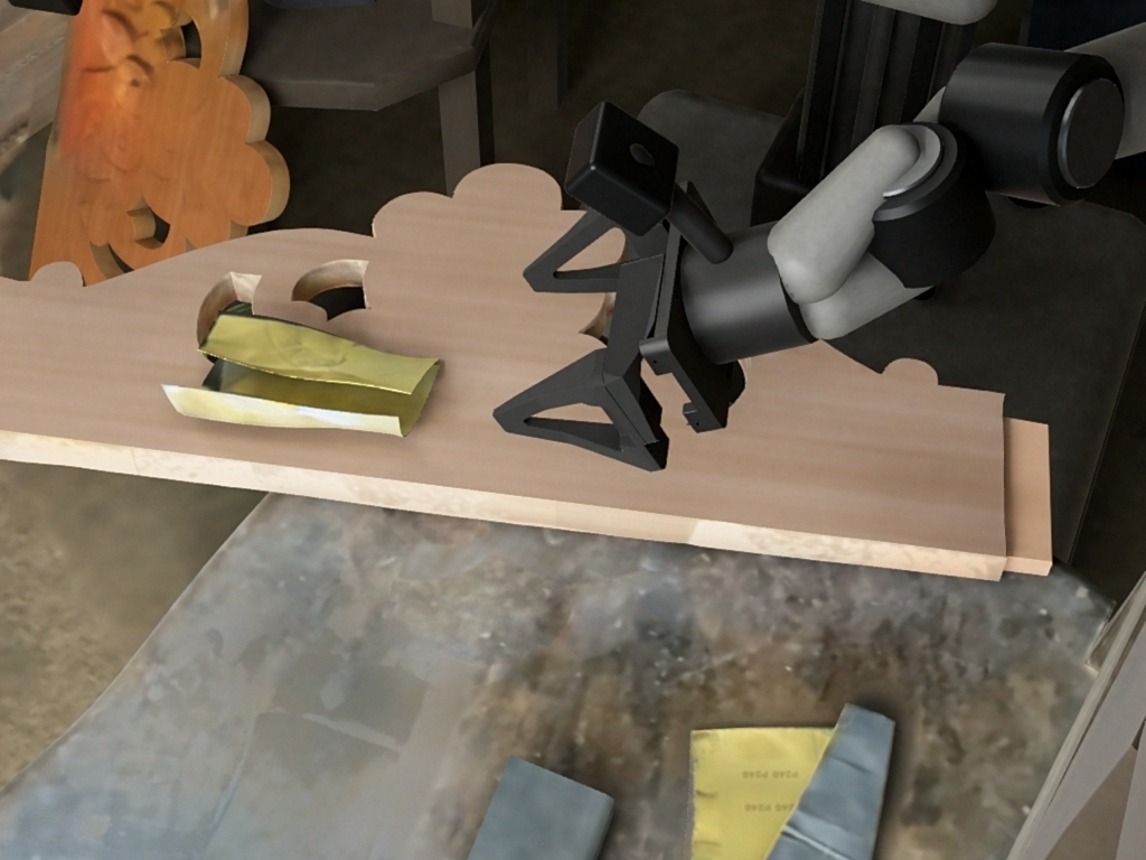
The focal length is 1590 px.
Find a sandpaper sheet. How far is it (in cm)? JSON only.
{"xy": [848, 832], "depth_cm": 69.7}
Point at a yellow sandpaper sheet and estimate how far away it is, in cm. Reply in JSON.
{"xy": [744, 796], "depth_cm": 71.1}
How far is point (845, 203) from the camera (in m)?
0.668
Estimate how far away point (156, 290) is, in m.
0.881
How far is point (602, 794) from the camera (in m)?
0.700
